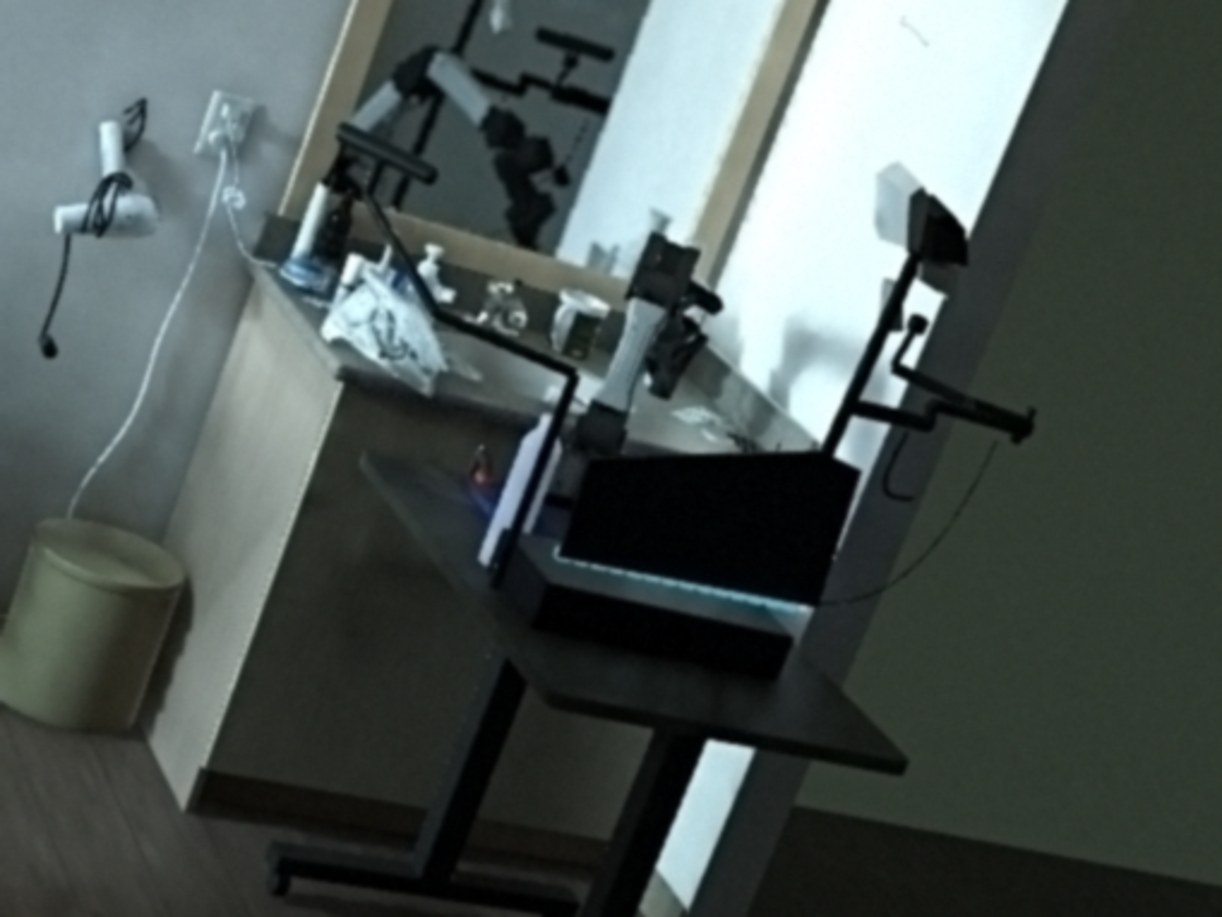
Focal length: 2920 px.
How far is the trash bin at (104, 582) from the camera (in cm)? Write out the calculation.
Actual size ≈ 38.5 cm
Edge pixels: (52, 725), (118, 528)
Apparent size = √((118 − 52)² + (725 − 528)²) = 208 px
Depth = focal length × actual size ÷ apparent size = 2920 × 38.5 ÷ 208 = 540.5 cm
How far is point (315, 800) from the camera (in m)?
5.17
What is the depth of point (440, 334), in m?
5.24
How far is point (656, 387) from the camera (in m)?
5.19
